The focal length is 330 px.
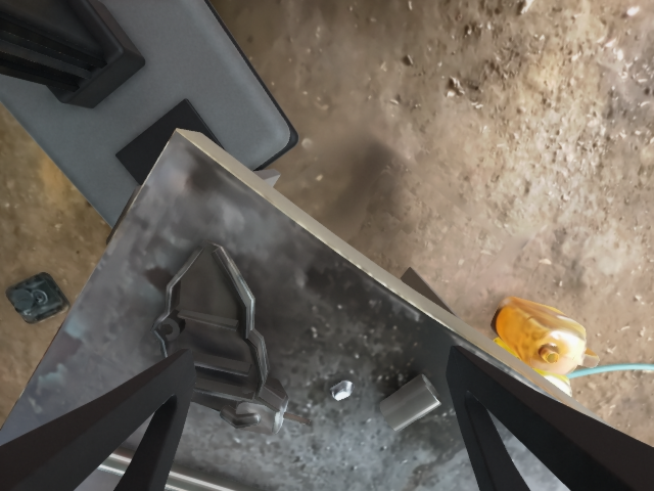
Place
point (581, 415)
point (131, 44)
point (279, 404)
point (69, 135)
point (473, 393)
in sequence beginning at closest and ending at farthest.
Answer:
point (581, 415)
point (473, 393)
point (279, 404)
point (131, 44)
point (69, 135)

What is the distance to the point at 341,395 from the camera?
0.774 feet

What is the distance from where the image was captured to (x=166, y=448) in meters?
0.094

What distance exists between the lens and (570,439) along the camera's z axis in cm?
6.1

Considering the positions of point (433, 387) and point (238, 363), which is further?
point (433, 387)

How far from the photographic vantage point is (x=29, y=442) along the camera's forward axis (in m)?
0.061

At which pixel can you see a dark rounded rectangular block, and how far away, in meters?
(38,299), 0.973 meters

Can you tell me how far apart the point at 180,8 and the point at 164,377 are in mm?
767

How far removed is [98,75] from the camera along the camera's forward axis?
0.590 meters

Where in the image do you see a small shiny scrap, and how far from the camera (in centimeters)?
(335, 393), 23.5 centimeters

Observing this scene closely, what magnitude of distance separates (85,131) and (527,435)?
2.864 feet

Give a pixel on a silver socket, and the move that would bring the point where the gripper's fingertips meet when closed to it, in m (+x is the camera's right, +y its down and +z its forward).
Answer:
[392,407], offset (0.048, 0.073, 0.114)

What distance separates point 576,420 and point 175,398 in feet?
0.340

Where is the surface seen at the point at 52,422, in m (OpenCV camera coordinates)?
(-0.056, 0.036, 0.067)

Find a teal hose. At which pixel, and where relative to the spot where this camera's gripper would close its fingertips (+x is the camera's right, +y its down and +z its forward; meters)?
(602, 368), offset (0.894, 0.359, 0.948)

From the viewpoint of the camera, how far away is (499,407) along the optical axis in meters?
0.083

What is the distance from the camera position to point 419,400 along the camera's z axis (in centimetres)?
22.2

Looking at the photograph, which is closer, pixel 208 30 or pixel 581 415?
pixel 581 415

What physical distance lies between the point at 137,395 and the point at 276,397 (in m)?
0.145

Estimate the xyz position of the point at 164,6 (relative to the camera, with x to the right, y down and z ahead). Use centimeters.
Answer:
(-31.3, -45.8, 63.0)

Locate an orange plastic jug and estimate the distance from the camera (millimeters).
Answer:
[564, 347], 819 millimeters

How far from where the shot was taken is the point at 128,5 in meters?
0.629
